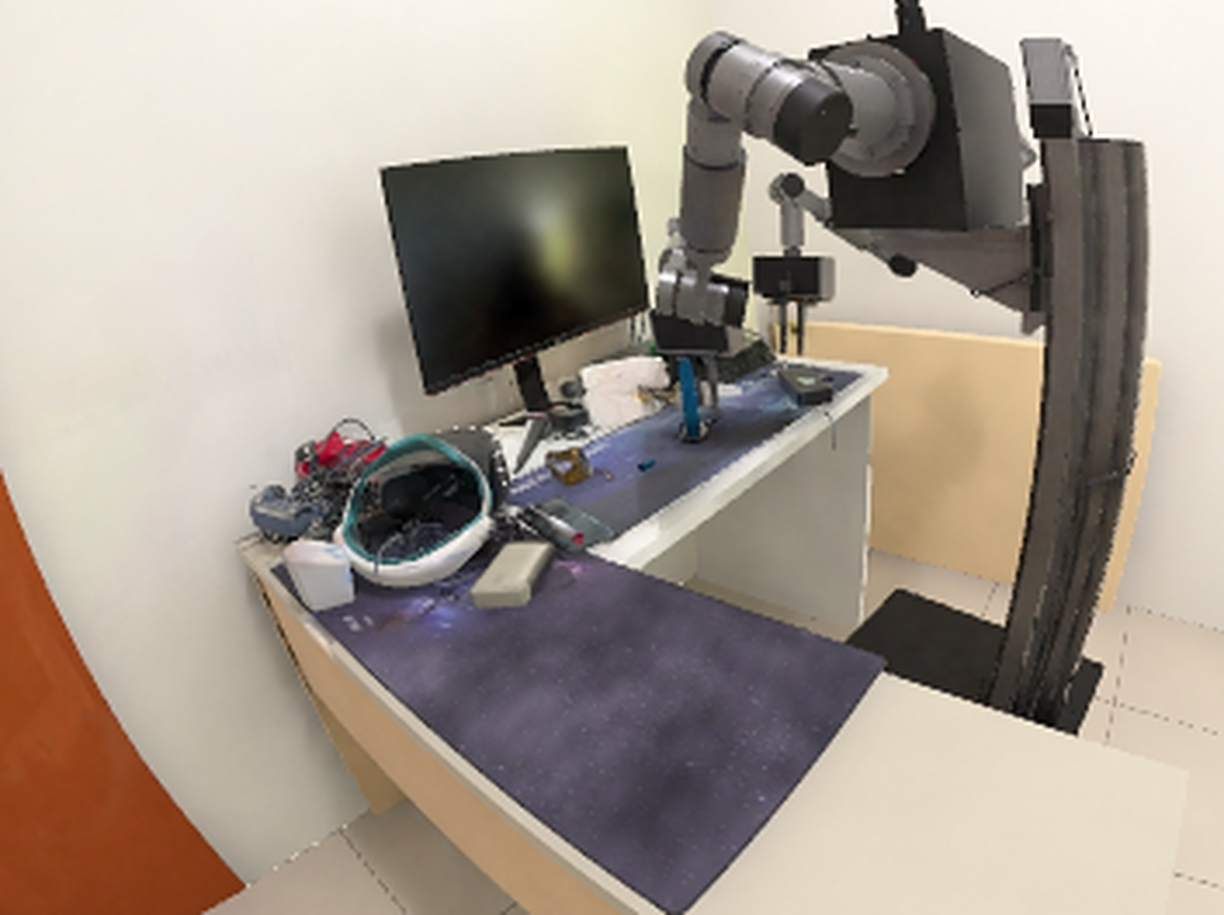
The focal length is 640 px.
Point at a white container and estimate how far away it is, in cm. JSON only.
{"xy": [317, 587], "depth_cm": 76.7}
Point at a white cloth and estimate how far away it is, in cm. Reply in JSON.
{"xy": [612, 389], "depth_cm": 130.7}
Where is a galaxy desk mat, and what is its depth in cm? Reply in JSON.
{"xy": [754, 421], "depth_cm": 113.7}
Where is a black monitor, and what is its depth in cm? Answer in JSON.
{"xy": [556, 268], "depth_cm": 118.4}
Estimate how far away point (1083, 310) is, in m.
0.553
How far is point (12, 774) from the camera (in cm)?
76.7
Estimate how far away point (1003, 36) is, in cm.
107.5
